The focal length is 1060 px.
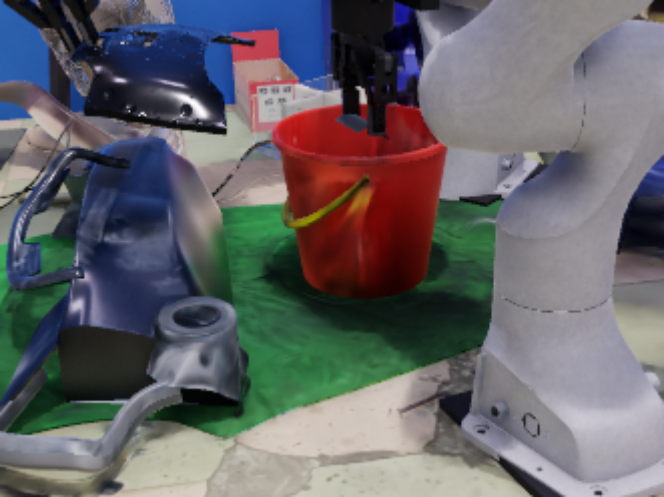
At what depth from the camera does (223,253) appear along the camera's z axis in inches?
55.03

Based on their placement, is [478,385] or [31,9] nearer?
[478,385]

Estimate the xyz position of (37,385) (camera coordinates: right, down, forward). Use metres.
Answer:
(-0.294, 0.137, 1.061)

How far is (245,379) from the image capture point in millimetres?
1131

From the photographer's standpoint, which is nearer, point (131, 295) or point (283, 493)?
point (283, 493)

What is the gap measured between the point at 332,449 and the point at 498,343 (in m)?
0.189

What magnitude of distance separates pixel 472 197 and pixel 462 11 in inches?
10.81

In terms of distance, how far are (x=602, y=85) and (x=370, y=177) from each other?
1.268 ft

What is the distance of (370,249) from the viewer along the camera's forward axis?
1.259 metres

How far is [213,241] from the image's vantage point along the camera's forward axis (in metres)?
1.375

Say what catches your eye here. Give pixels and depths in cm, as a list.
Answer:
- mudguard (53, 123): 167.5 cm
- large dark plastic panel (175, 343): 105.3 cm

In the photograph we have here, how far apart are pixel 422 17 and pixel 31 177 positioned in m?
0.694

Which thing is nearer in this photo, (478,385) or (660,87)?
(660,87)

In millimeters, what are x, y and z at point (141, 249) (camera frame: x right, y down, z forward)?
(-208, 1, 1164)

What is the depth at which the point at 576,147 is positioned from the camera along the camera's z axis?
35.85 inches

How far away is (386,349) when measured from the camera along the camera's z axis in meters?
1.183

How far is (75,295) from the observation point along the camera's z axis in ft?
3.588

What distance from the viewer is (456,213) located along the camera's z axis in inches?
60.63
